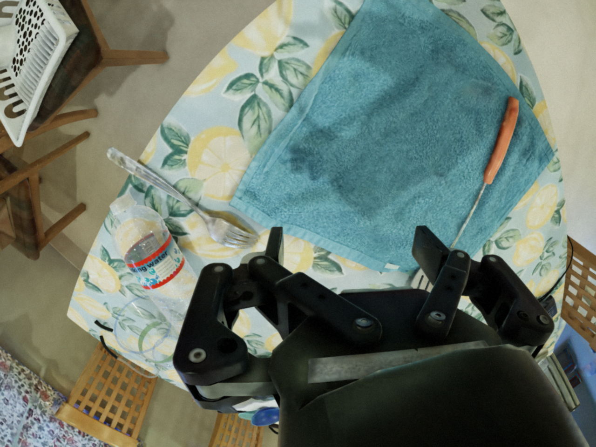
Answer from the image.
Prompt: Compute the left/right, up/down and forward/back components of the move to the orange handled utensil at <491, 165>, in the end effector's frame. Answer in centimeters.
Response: right by 18.1 / up by 3.9 / forward by 8.2

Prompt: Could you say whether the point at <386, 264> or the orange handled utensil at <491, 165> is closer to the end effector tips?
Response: point at <386, 264>

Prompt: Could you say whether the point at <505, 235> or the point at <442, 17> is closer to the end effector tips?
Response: point at <442, 17>

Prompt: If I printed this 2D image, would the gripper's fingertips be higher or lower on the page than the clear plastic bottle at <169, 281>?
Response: higher

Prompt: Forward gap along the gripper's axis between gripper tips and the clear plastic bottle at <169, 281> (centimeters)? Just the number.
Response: 5.2

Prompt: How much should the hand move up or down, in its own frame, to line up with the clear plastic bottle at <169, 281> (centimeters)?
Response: down by 8.8

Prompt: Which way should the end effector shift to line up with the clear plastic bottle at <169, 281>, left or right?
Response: left

